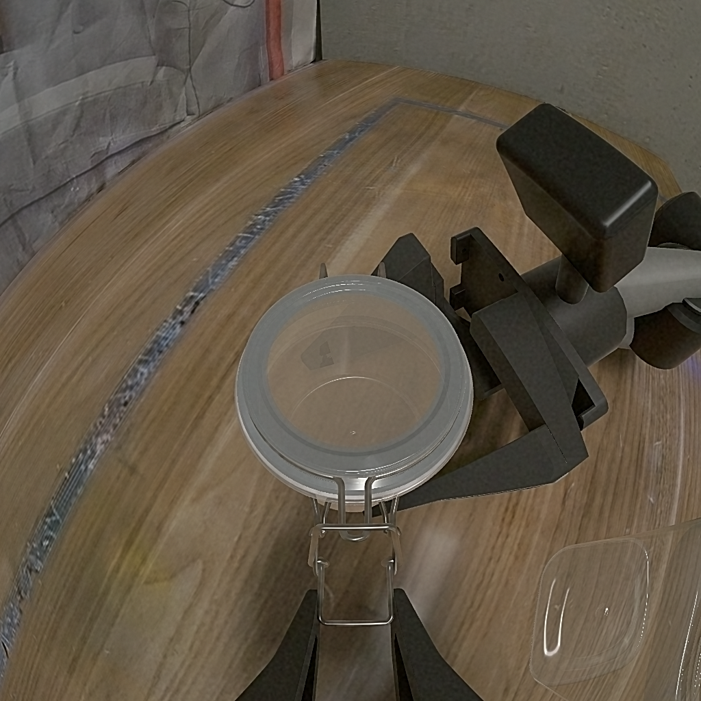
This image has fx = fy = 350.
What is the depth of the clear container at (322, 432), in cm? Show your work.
Actual span: about 6.5 cm
Endpoints: (234, 398), (434, 475)
Span in pixels = sqrt((434 - 234)^2 + (475 - 398)^2) = 214 px
Distance = focal length * actual span / span in pixels = 350 * 6.5 / 214 = 10.6 cm
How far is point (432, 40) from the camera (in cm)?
47.8
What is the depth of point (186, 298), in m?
0.234
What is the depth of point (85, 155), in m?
0.286
